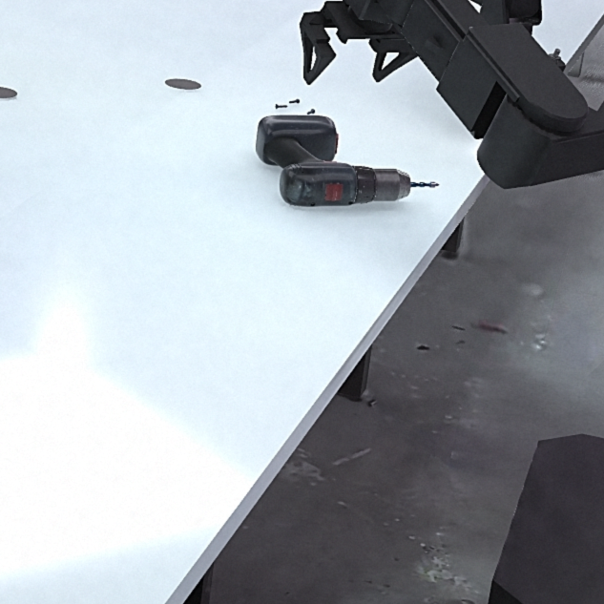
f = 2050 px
**what depth is the spot at <472, 68> at
A: 7.5 feet
B: 11.3 feet**
A

**Say the depth of the dark cordless drill at <280, 140>.
A: 8.8 feet
B: 4.4 feet**
A

**Checking: how far is the spot at <562, 131> from my camera right now?
A: 7.3 feet
B: 5.2 feet**
A

**I'd like the distance from the camera to the spot at <507, 22>.
A: 14.4 feet
B: 3.9 feet
C: 6.0 feet
D: 9.3 feet**
D

**Quick one: depth of the spot at <527, 533>?
A: 6.4 feet
B: 20.4 feet
C: 9.5 feet
D: 13.9 feet**
C

**Could you estimate how far the spot at <531, 115> is from the camera?
A: 13.3 feet
B: 7.3 feet**
B

**Depth estimate for the spot at <442, 6>, please.
A: 7.7 feet
B: 16.2 feet**
A

**Checking: how far is the spot at <297, 121> from my camera right now?
A: 5.2 feet
B: 26.1 feet
C: 15.2 feet
D: 8.9 feet**
D

